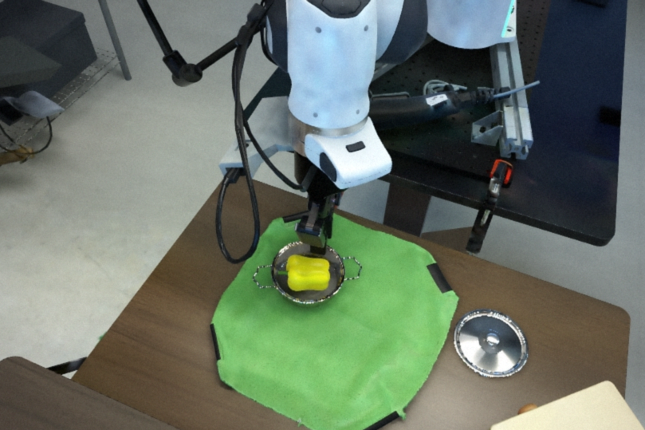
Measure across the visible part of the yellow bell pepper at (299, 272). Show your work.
Actual span ~ 6.7 cm
Endpoints: (278, 272), (329, 272)
Apparent span = 329 - 278 = 51 px
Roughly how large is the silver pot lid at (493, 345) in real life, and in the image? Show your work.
Actual span ~ 9.6 cm
Endpoints: (463, 316), (518, 370)
Apparent span = sqrt((518 - 463)**2 + (370 - 316)**2) = 77 px
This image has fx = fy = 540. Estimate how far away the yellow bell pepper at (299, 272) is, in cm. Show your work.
Depth = focal length * actual span / apparent span = 540 * 6.7 / 51 = 70.9 cm
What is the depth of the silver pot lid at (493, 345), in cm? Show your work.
Depth = focal length * actual span / apparent span = 540 * 9.6 / 77 = 67.3 cm
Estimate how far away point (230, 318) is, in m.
0.691
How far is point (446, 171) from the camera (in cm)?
82.9
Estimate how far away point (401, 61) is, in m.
0.620
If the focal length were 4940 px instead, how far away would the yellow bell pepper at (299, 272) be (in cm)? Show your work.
Depth = focal length * actual span / apparent span = 4940 * 6.7 / 51 = 649.0 cm
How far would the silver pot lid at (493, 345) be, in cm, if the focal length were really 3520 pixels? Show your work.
Depth = focal length * actual span / apparent span = 3520 * 9.6 / 77 = 438.9 cm
